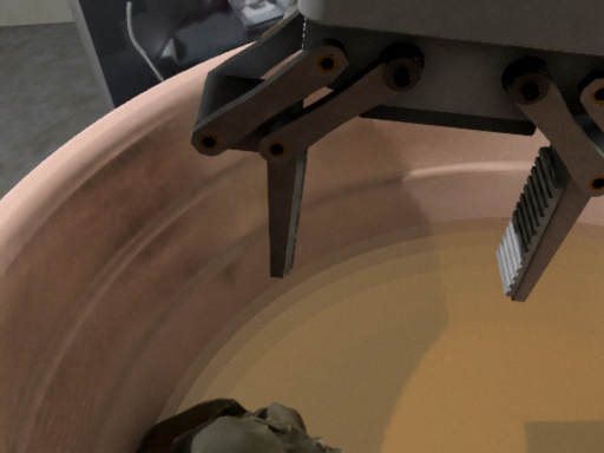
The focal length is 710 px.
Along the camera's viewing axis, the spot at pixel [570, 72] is 0.194 m out.
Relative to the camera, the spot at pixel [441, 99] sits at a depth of 0.202 m.
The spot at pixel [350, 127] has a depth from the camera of 0.359 m.
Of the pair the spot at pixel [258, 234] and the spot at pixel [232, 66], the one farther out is the spot at pixel [258, 234].
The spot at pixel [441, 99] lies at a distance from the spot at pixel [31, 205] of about 0.153 m.
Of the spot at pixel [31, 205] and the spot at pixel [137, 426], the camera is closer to the spot at pixel [31, 205].
